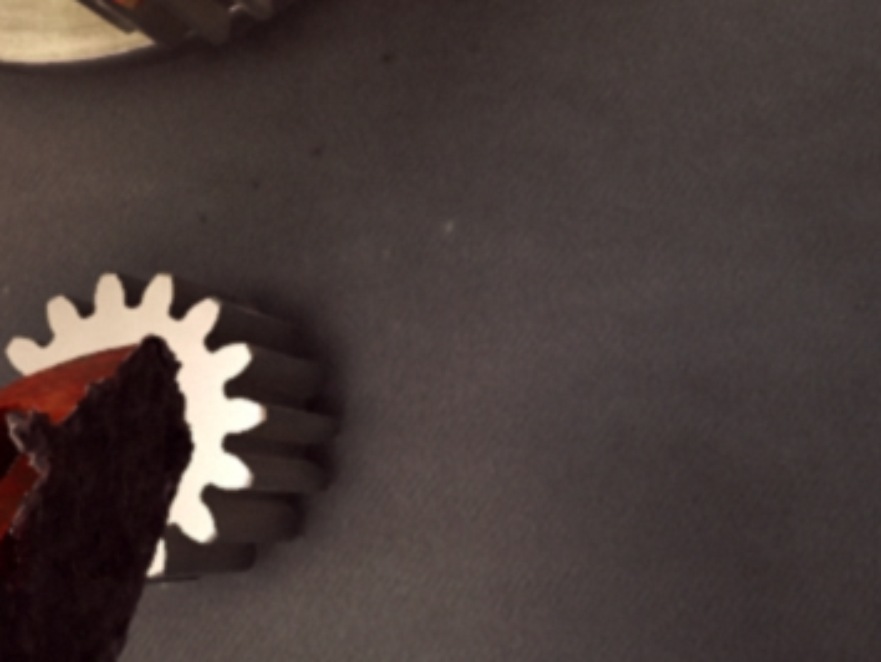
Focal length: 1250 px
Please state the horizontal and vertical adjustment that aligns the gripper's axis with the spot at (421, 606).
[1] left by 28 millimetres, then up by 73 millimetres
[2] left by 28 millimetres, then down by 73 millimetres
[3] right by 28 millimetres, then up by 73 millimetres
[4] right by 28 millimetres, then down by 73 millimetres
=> [2]
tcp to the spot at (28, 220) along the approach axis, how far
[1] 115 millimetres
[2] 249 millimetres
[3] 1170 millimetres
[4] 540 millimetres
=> [1]
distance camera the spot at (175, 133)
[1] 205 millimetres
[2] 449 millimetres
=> [1]
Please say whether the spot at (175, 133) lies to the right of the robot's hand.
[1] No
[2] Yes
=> [1]
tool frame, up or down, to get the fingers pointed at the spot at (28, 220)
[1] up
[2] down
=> [2]
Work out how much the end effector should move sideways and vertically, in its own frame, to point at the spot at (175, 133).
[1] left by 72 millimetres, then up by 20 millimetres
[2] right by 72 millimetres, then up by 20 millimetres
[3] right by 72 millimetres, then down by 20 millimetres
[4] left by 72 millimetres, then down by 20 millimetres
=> [4]
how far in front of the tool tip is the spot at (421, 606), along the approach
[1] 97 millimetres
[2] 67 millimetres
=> [2]
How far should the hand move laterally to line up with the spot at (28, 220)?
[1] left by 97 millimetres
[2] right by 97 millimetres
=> [1]
